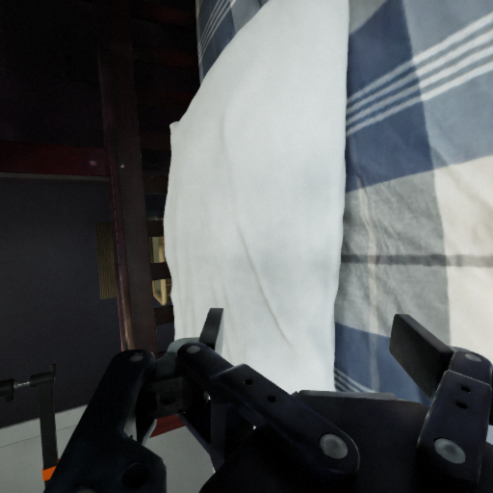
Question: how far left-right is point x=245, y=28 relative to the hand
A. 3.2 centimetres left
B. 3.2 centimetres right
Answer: A. 3.2 centimetres left

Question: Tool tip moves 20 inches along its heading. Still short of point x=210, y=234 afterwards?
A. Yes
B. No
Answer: B. No

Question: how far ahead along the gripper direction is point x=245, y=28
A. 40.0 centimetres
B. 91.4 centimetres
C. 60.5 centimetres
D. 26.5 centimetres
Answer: D. 26.5 centimetres

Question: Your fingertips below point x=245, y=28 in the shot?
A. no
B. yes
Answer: B. yes

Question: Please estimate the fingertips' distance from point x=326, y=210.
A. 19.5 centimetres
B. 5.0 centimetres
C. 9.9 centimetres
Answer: A. 19.5 centimetres

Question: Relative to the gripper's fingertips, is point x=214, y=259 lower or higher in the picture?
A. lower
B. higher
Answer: B. higher

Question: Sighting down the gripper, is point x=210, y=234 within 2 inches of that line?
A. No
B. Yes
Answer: A. No

